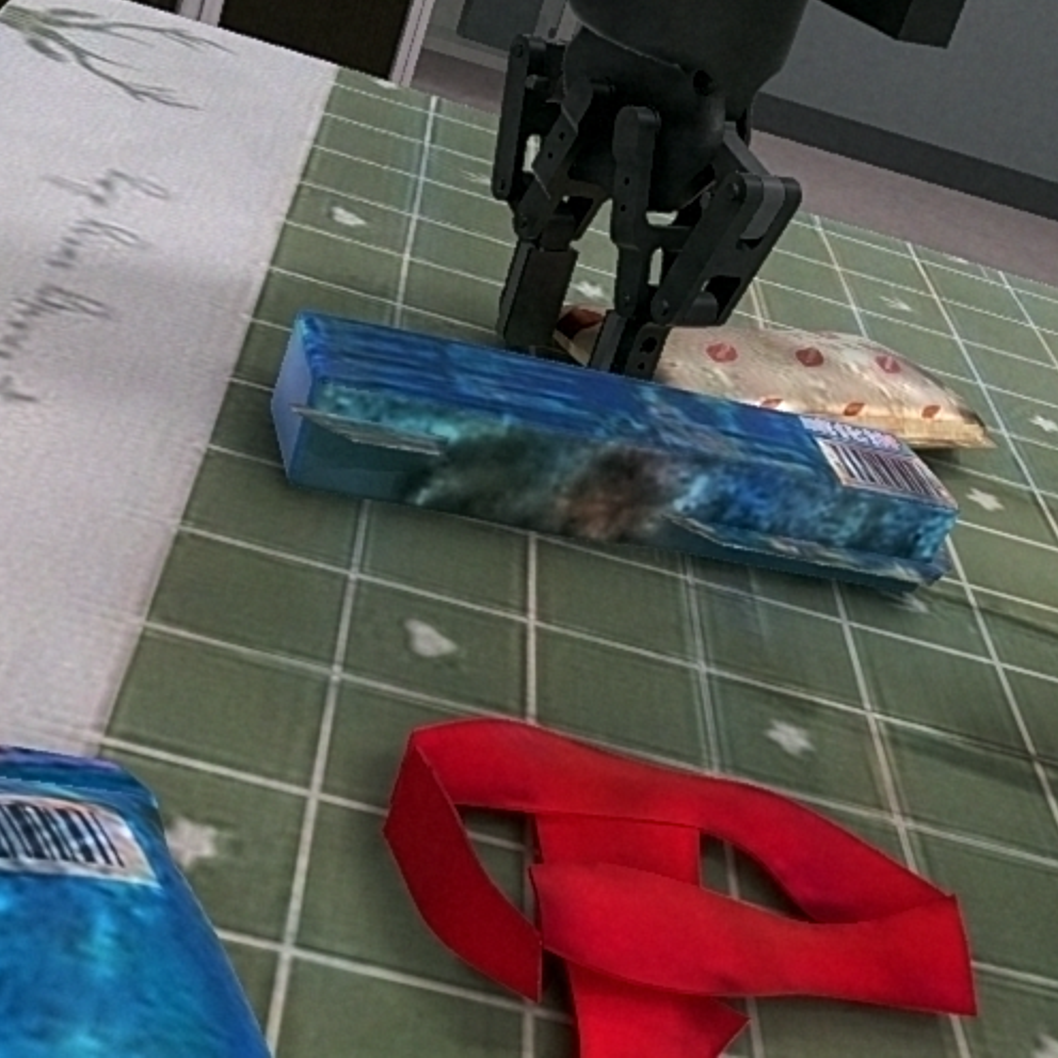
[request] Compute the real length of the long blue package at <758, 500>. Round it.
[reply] 21 cm
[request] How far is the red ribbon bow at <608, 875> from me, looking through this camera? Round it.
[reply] 40 cm
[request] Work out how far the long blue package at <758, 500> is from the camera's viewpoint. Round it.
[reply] 57 cm
